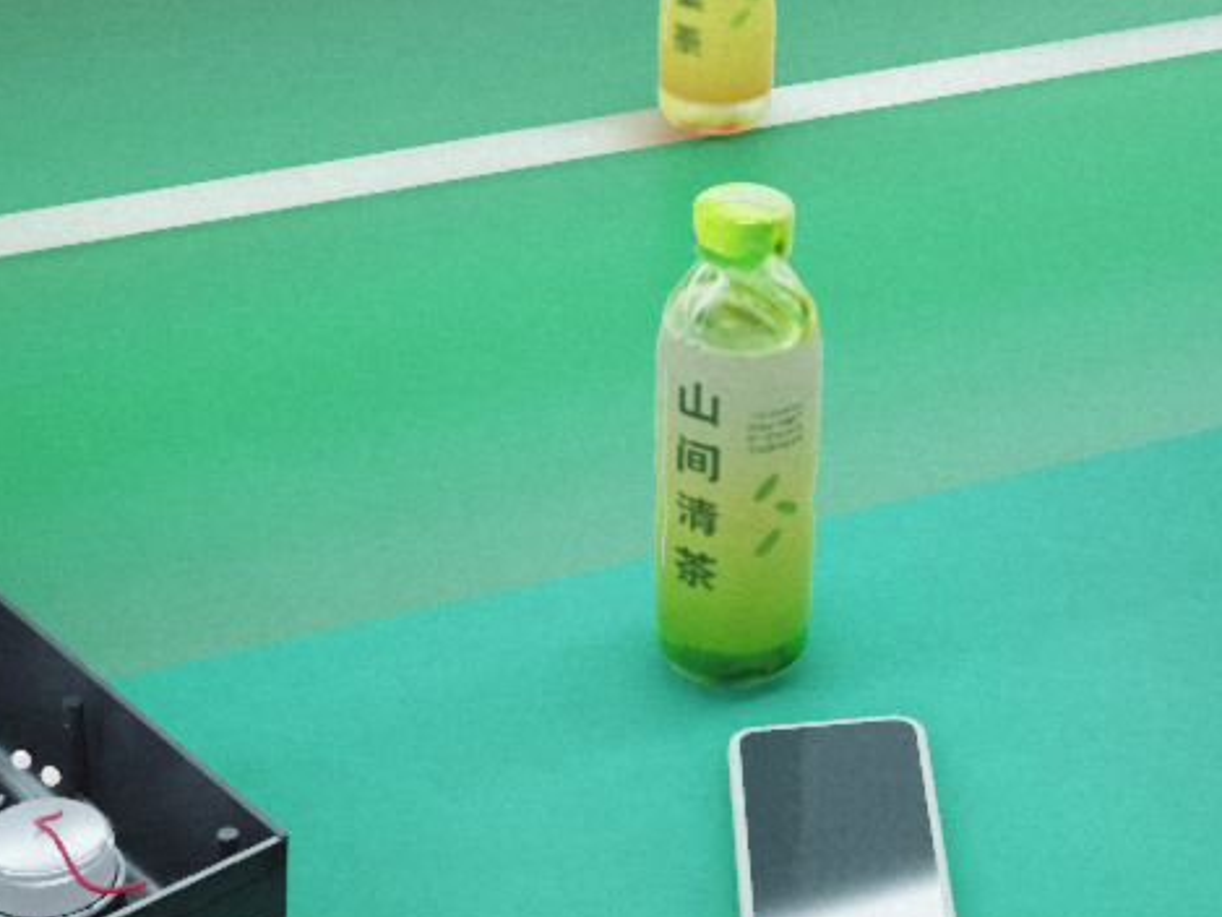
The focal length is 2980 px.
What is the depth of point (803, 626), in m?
1.195
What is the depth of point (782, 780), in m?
1.126
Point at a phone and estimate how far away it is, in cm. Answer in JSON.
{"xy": [842, 860], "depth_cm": 108.4}
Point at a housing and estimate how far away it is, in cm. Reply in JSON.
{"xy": [14, 892], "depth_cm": 92.0}
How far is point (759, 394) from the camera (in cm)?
112.4
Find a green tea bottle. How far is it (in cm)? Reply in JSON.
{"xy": [707, 399], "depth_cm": 112.7}
